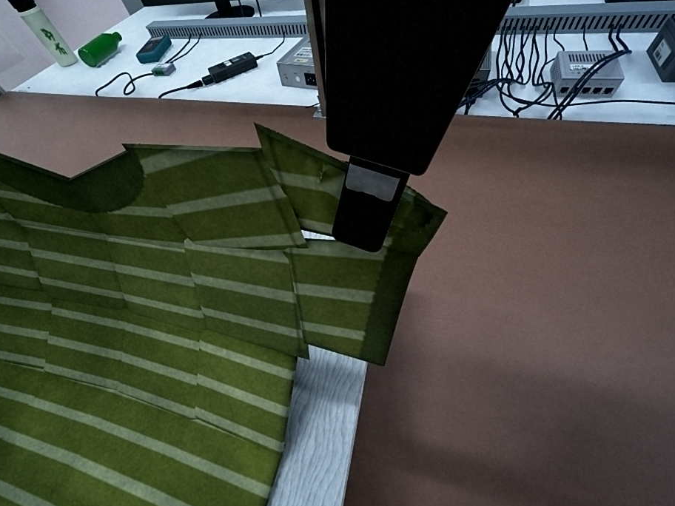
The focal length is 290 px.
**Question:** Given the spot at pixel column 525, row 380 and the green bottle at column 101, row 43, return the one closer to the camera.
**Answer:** The spot at pixel column 525, row 380.

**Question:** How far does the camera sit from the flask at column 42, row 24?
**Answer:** About 93.0 centimetres.

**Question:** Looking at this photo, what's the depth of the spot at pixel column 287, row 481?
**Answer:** About 19.2 centimetres.

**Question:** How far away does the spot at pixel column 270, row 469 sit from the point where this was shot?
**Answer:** About 19.2 centimetres.

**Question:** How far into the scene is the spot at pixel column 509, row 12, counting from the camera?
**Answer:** About 74.2 centimetres.

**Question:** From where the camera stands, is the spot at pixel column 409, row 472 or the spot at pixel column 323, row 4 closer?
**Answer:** The spot at pixel column 409, row 472.

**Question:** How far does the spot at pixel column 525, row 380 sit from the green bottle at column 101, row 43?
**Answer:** About 147.4 centimetres.

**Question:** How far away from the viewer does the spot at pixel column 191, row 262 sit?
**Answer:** About 18.8 centimetres.

